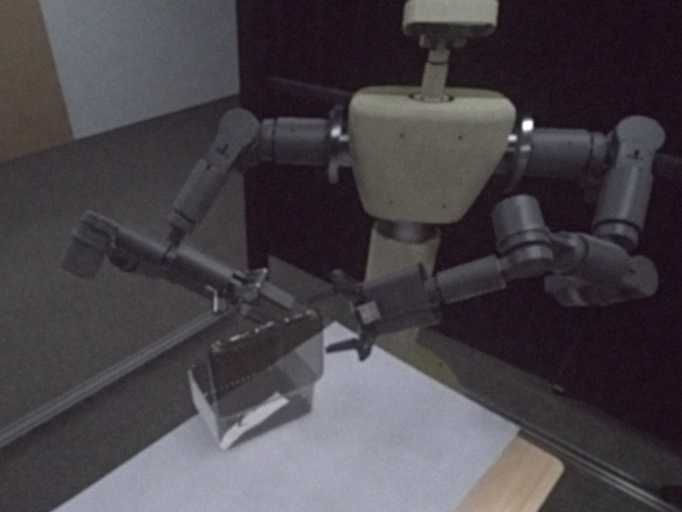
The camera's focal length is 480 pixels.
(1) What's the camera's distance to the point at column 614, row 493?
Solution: Approximately 1.69 m.
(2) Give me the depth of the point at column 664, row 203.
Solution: Approximately 1.67 m.
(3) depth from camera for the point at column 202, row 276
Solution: Approximately 0.74 m.
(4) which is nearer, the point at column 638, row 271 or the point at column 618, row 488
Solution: The point at column 638, row 271.
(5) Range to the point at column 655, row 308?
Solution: Approximately 1.78 m.
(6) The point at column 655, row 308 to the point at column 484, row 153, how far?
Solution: Approximately 1.15 m.
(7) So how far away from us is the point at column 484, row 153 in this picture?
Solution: Approximately 1.01 m.
